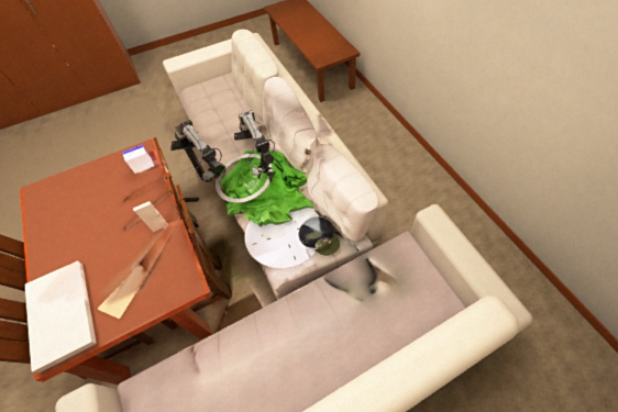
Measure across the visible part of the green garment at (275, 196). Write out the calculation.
Real span: about 46.3 cm
Edges: (254, 222), (298, 170)
Span in the image = sqrt((298 - 254)^2 + (222 - 170)^2) = 68 px
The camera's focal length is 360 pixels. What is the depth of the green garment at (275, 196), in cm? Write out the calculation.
Distance = focal length * real span / span in the image = 360 * 46.3 / 68 = 245.1 cm
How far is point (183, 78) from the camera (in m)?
2.987
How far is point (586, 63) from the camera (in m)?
1.687
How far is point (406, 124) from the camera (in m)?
3.337
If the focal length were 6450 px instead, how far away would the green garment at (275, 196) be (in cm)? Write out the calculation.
Distance = focal length * real span / span in the image = 6450 * 46.3 / 68 = 4391.7 cm
